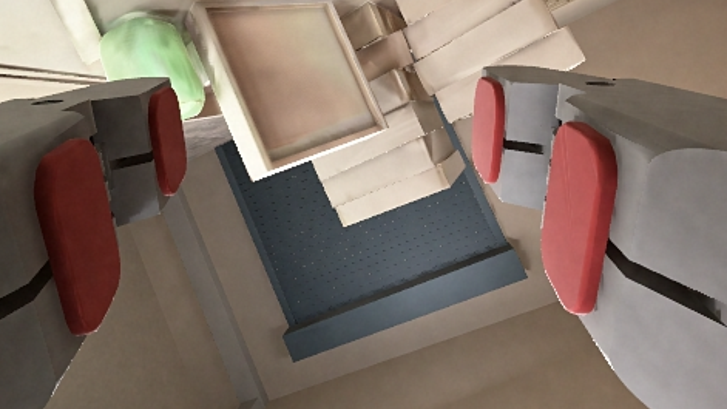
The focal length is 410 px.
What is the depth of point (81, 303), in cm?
6.3
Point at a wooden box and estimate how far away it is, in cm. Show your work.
Pixel: (303, 111)
Edges: (254, 0), (320, 155)
Span in pixels = √((320 − 254)² + (155 − 0)²) = 168 px
Actual span ≈ 20.4 cm
Depth = focal length × actual span ÷ span in pixels = 410 × 20.4 ÷ 168 = 49.8 cm
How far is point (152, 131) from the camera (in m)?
0.11
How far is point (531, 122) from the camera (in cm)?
10.7
